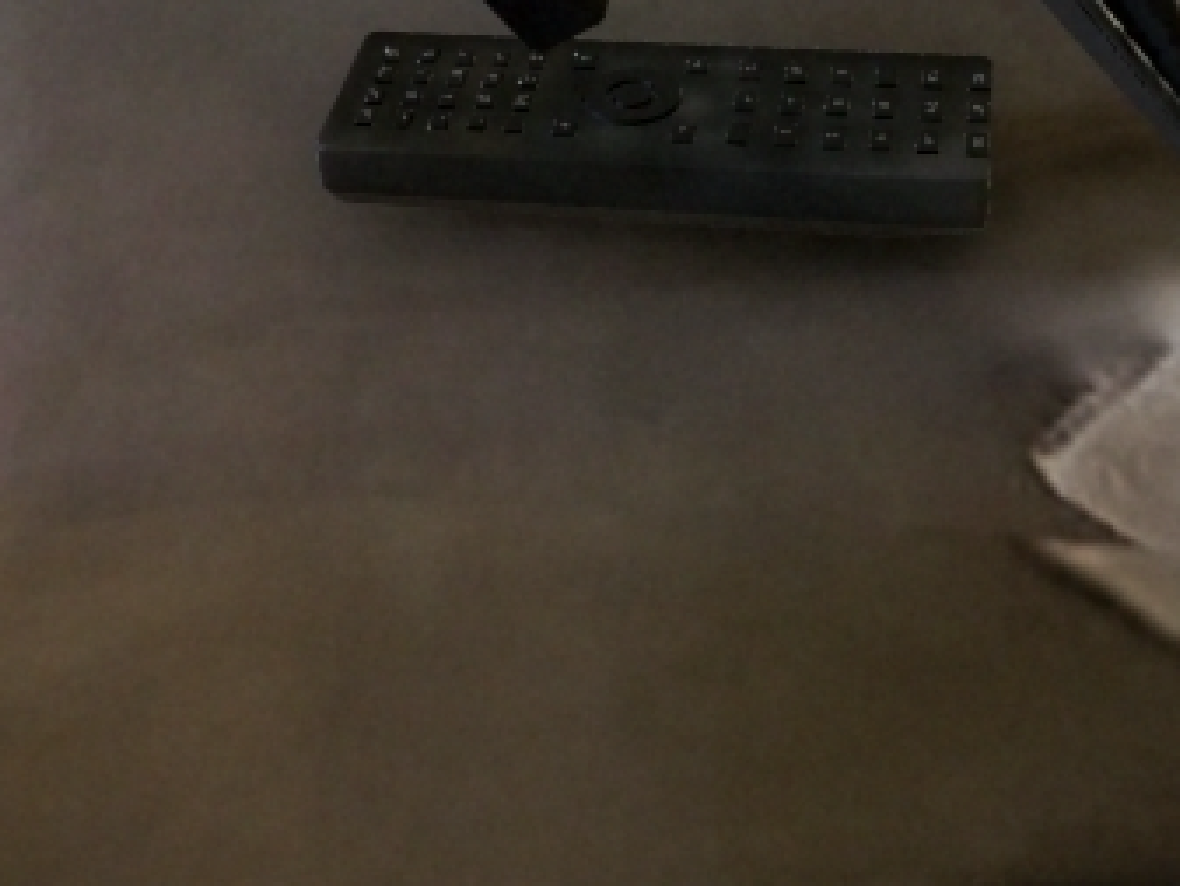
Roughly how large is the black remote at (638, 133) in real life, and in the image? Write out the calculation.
Physical size ≈ 15.8 cm
Edge pixels: (326, 120), (990, 148)
Size in the image = √((990 - 326)² + (148 - 120)²) = 665 px
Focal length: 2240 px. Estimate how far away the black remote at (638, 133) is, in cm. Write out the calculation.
Distance = focal length × physical size / size in the image = 2240 × 15.8 / 665 = 53.2 cm
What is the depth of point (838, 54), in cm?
55.6
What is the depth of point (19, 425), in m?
0.534
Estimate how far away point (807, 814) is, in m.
0.444
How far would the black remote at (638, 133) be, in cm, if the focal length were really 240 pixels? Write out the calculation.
Distance = focal length × physical size / size in the image = 240 × 15.8 / 665 = 5.7 cm
